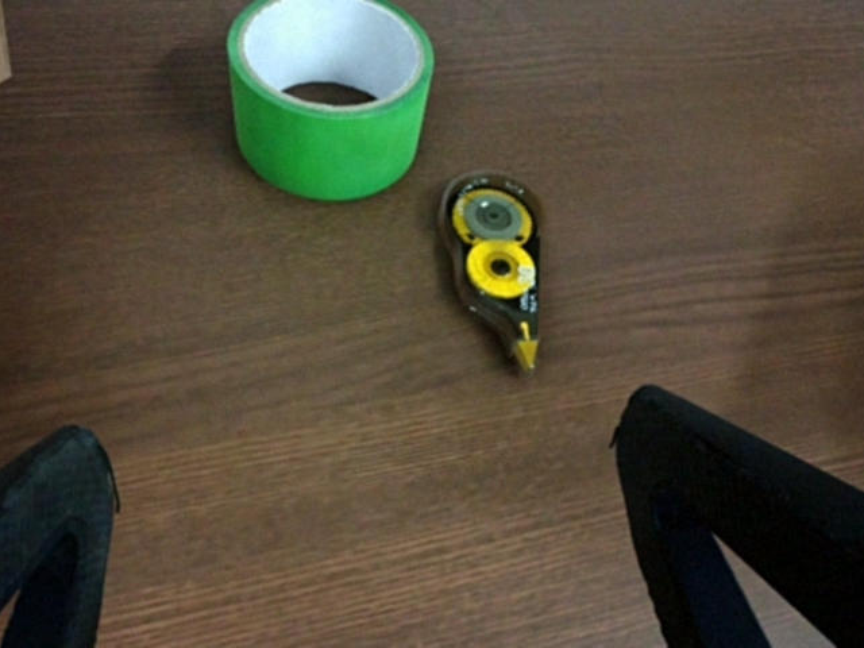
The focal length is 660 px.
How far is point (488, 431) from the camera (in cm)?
25.7
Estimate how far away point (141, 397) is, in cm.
24.8
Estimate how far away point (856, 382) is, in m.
0.289
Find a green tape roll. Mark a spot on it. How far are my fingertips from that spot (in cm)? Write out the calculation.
Where the fingertips would meet: at (365, 436), depth ≈ 9.5 cm
Green tape roll: at (354, 39), depth ≈ 32.6 cm
Forward = object depth - fingertip depth = 32.6 - 9.5 = 23.1 cm
Right of the fingertips ≈ -1.3 cm
Down from the fingertips ≈ -15.7 cm
Straight-line distance = √(forward² + right² + down²) = √(23.1² + (-1.3)² + (-15.7)²) = 28.0 cm
